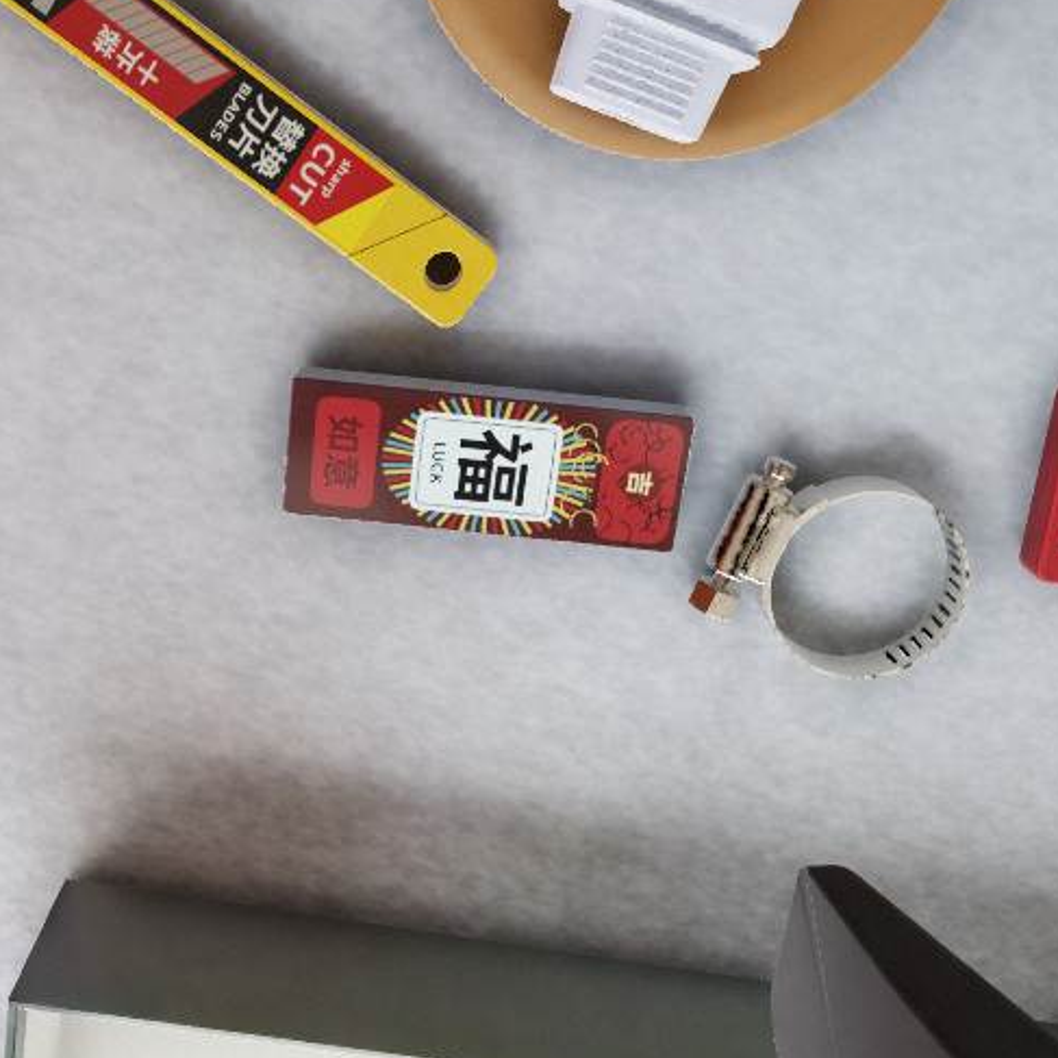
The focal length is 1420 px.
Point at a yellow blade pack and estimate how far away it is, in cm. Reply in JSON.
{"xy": [120, 5], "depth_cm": 21.6}
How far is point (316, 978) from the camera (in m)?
0.260
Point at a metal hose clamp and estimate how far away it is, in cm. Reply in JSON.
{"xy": [759, 509], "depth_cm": 23.7}
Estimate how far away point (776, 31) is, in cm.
18.5
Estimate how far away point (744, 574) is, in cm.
24.1
